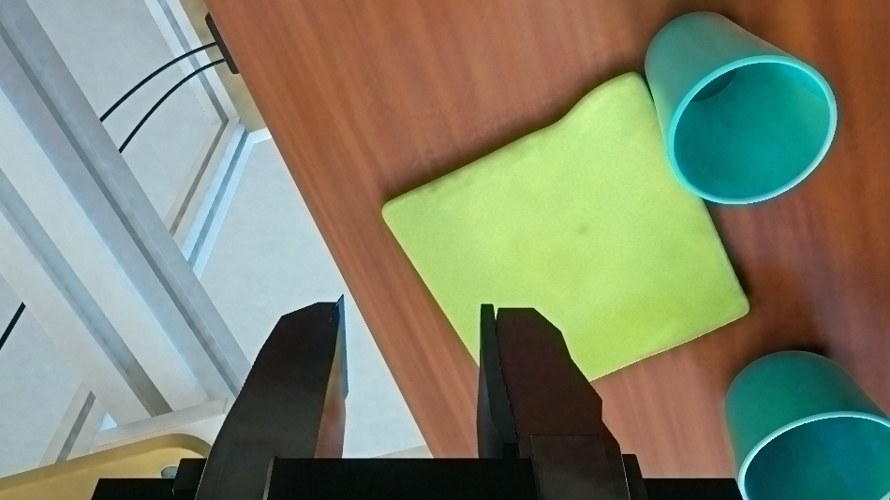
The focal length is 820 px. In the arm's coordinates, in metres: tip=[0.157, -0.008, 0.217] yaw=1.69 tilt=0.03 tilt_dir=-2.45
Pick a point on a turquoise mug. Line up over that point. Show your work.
Turquoise mug: pixel (813, 407)
Spot straight below the gripper: (416, 97)
Error right in the image ≈ 0.133 m
Error up in the image ≈ -0.093 m
Image right, in the arm's axes = (cos(yaw), sin(yaw)) = (cos(1.69), sin(1.69)) = (-0.119, 0.993)
Image up, in the arm's axes = (-sin(yaw), cos(yaw)) = (-0.993, -0.119)
Move = error right × image right + error up × image up = 0.133 × (-0.119, 0.993) + (-0.093) × (-0.993, -0.119) = (0.077, 0.143) m
Goal = tip + move = (0.157, -0.008) + (0.077, 0.143) = (0.234, 0.135) m
Distance to move = √(0.077² + 0.143²) = 0.162 m
Already lined up (within 0.02 m)? 0.162 ≥ 0.02, so no
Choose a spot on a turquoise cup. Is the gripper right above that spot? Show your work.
Turquoise cup: pixel (728, 122)
Spot straight below the gripper: (416, 97)
Error right in the image ≈ 0.093 m
Error up in the image ≈ 0.001 m
Image right, in the arm's axes = (cos(yaw), sin(yaw)) = (cos(1.69), sin(1.69)) = (-0.119, 0.993)
Image up, in the arm's axes = (-sin(yaw), cos(yaw)) = (-0.993, -0.119)
Move = error right × image right + error up × image up = 0.093 × (-0.119, 0.993) + 0.001 × (-0.993, -0.119) = (-0.012, 0.092) m
Goal = tip + move = (0.157, -0.008) + (-0.012, 0.092) = (0.145, 0.084) m
Distance to move = √((-0.012)² + 0.092²) = 0.093 m
Lined up (within 0.02 m)? 0.093 ≥ 0.02, so no
